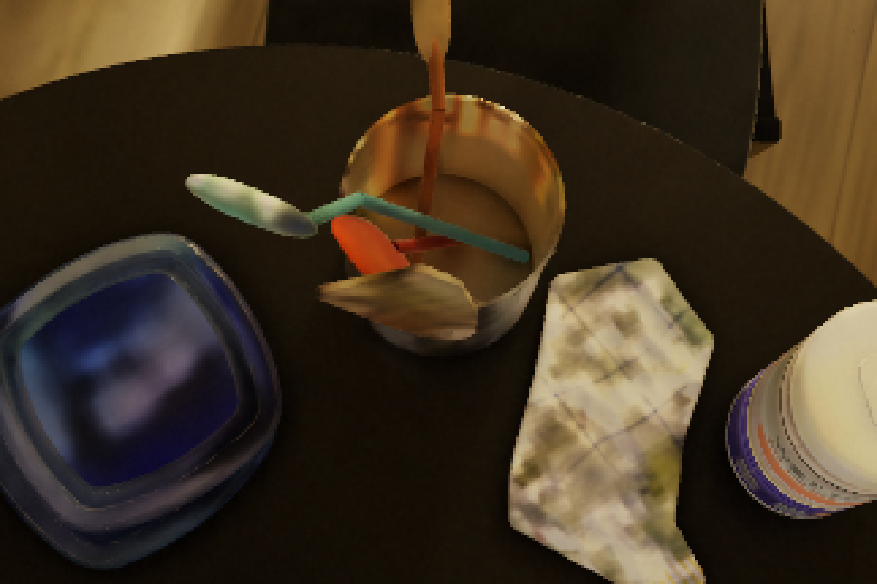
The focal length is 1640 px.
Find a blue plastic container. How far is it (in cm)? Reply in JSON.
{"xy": [156, 340], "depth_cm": 107.5}
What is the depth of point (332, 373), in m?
1.108
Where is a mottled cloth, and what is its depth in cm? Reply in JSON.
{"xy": [604, 501], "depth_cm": 108.3}
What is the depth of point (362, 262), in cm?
92.3
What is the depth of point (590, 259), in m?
1.145
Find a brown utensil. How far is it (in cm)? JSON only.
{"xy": [427, 302], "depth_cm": 88.2}
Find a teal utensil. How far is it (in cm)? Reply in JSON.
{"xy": [232, 194], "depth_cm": 89.5}
